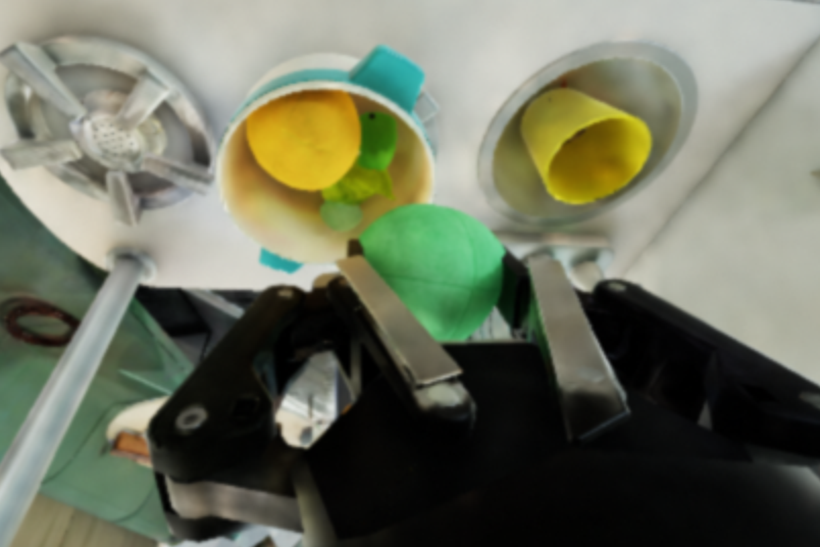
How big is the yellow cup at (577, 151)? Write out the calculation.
Real size ≈ 7.9 cm
Opposite edges: (557, 199), (600, 102)
Size in pixels = √((600 − 557)² + (199 − 102)²) = 106 px
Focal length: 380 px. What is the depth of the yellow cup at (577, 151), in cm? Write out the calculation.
Depth = focal length × real size / size in pixels = 380 × 7.9 / 106 = 28.3 cm
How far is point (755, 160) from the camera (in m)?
0.291
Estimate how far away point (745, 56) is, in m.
0.262
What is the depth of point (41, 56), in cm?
22.7
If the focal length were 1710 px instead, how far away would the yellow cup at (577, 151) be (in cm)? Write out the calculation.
Depth = focal length × real size / size in pixels = 1710 × 7.9 / 106 = 127.4 cm
